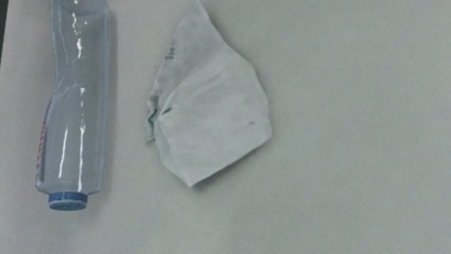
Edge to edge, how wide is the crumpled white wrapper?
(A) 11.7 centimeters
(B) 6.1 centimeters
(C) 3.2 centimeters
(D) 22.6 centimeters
A
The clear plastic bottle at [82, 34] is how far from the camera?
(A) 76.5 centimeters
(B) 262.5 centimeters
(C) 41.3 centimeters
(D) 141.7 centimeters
C
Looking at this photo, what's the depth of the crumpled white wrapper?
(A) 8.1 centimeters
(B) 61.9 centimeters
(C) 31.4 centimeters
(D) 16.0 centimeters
C
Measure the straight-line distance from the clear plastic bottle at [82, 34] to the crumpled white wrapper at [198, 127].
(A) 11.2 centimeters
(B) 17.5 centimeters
B
